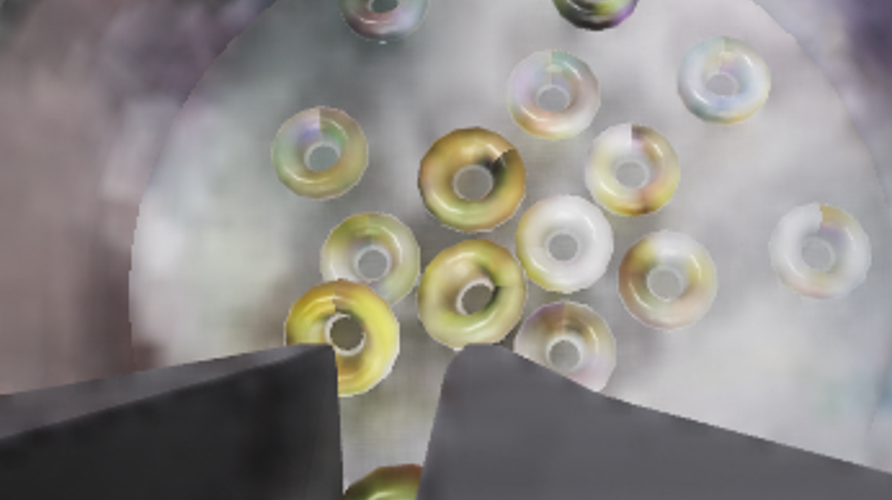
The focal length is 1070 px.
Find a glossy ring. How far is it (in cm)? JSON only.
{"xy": [447, 266], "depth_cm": 10.4}
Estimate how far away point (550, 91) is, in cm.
11.5
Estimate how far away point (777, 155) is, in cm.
11.3
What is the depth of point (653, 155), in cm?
10.9
